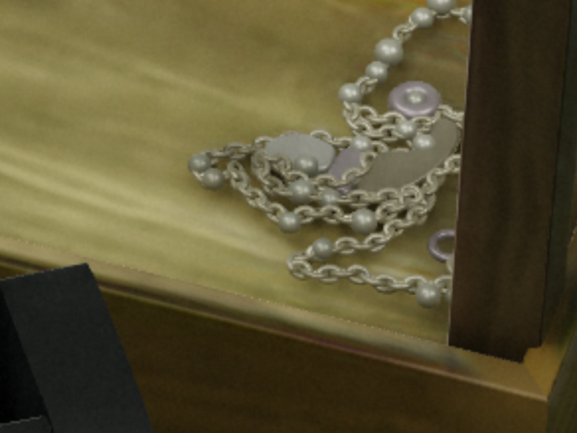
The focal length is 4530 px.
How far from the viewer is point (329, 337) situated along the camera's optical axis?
78.0 cm

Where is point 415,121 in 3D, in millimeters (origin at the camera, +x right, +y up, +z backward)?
(24, 18, -867)

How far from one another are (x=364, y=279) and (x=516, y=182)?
88 millimetres

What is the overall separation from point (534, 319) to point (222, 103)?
0.393 feet

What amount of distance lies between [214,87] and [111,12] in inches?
1.16

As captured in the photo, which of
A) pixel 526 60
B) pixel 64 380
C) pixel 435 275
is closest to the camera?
pixel 64 380

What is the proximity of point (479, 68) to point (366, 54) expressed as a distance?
0.146m

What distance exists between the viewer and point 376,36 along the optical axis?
0.887 meters

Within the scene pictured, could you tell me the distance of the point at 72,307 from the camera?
23.97 inches

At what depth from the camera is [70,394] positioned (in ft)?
1.958

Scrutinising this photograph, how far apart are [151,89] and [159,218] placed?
1.39 inches

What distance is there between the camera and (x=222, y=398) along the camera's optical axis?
0.797 meters

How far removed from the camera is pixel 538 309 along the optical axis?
0.772 metres

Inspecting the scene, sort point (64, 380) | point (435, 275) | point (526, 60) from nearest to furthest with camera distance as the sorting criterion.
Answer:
point (64, 380) → point (526, 60) → point (435, 275)

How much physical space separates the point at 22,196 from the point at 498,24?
0.498 ft

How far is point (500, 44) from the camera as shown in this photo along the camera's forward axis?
733 millimetres

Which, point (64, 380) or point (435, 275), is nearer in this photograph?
point (64, 380)

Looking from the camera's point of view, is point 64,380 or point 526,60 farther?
point 526,60

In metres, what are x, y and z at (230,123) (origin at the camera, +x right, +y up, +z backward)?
(-0.011, 0.018, -0.869)

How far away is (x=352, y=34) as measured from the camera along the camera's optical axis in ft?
2.912

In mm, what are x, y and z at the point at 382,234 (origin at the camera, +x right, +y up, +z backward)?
(18, -3, -845)

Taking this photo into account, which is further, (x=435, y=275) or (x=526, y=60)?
(x=435, y=275)

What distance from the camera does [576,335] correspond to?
78.4cm
